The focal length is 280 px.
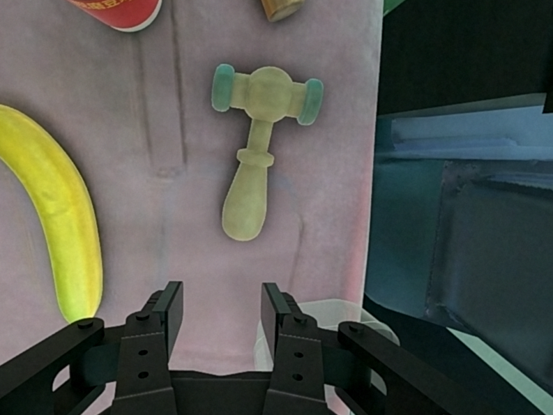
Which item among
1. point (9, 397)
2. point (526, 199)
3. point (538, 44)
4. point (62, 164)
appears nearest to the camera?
point (9, 397)

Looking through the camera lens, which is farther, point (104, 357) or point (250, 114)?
point (250, 114)

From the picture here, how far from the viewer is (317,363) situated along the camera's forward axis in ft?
0.248

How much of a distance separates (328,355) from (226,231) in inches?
5.18

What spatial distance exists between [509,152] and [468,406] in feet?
1.704

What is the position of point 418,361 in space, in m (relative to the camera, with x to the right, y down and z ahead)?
(0.037, 0.045, 0.092)

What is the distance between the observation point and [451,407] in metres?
0.075

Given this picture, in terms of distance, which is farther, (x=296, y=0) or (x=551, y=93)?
(x=551, y=93)

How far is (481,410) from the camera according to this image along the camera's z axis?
0.075m

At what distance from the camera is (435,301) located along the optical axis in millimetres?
475

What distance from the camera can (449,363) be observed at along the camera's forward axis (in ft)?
1.573

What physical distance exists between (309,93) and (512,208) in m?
0.285

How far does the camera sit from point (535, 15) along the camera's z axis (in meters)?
0.258

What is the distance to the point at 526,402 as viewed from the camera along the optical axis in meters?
0.428

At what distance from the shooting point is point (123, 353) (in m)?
0.068

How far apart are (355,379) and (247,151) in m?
0.148

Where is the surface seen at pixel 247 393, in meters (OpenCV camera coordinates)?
(-0.009, 0.046, 0.070)
